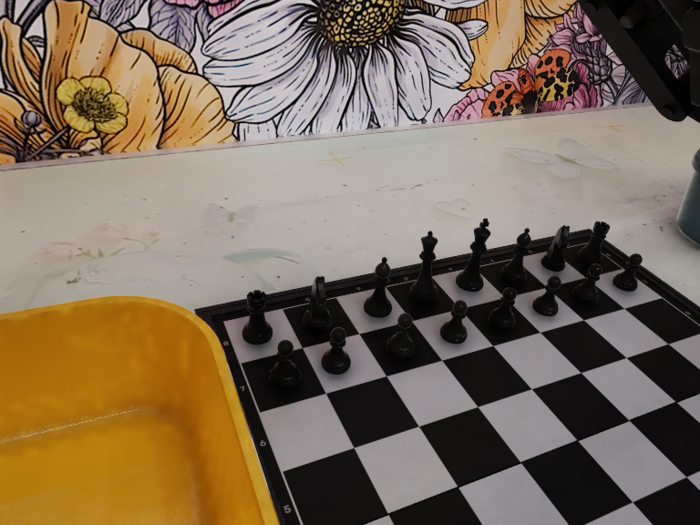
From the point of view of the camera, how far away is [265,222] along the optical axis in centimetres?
45.2

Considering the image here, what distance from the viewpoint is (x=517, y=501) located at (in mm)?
247

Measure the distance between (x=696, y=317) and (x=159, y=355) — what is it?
33.4cm

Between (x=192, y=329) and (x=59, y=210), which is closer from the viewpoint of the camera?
(x=192, y=329)

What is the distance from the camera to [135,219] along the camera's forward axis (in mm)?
441

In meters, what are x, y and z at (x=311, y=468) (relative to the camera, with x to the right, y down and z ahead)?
(-0.017, 0.093, 0.253)

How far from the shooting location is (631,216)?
0.511m

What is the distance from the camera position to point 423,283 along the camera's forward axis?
0.351m

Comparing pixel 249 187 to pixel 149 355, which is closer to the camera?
pixel 149 355

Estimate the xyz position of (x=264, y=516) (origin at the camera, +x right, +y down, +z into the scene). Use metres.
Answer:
(-0.028, 0.082, 0.181)

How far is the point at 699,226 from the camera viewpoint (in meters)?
0.465

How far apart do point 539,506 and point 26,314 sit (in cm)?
24.2

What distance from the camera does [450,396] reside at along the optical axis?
11.58 inches

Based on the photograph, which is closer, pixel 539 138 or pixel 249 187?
pixel 249 187

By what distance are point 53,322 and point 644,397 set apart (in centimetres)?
30.3

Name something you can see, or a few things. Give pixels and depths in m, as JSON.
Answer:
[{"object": "black chess rook", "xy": [257, 307], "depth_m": 0.301}, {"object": "black chess pawn", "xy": [502, 313], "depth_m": 0.338}]

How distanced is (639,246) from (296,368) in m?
0.330

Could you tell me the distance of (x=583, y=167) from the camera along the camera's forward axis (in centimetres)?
59.3
